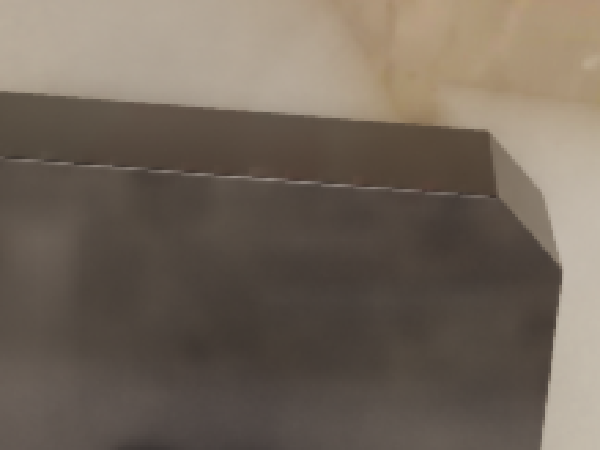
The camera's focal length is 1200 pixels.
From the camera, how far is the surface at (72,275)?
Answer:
40.9 in
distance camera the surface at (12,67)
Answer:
48.8 in
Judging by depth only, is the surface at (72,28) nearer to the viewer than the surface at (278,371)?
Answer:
no
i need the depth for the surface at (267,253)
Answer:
39.9 in
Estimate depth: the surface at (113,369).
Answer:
42.0 in
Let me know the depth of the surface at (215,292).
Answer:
40.6 in
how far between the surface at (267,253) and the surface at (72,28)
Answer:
14.1 in
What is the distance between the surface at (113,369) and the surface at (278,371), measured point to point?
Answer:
5.6 in
